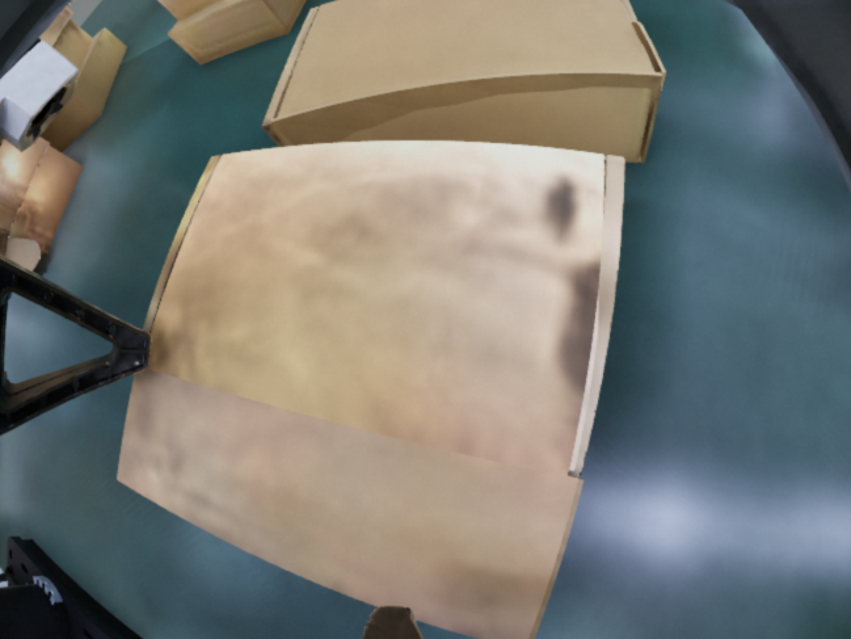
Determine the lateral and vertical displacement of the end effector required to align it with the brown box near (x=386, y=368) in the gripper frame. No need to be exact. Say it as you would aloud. left: zero centimetres / up: four centimetres
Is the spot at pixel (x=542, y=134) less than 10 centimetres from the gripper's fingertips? no
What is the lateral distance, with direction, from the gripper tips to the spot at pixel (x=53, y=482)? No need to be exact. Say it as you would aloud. left: twenty-eight centimetres
